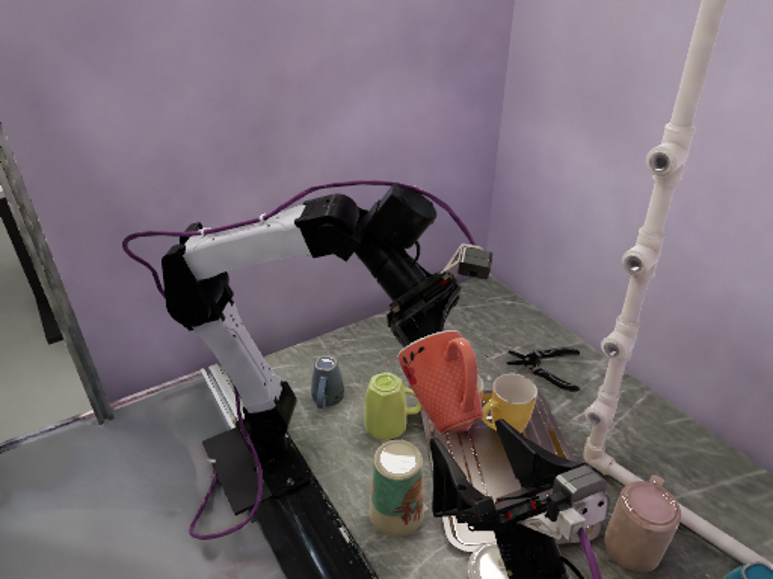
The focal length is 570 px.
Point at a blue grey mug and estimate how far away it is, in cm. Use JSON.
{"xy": [325, 397], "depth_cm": 115.2}
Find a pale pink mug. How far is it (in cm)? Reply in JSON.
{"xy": [640, 540], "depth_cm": 84.7}
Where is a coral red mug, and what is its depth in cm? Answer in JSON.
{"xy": [443, 388], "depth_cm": 64.7}
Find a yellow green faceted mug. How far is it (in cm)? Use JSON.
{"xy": [387, 394], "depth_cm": 104.8}
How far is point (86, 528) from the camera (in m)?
0.952
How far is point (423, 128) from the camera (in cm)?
129.3
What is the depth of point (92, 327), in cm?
110.0
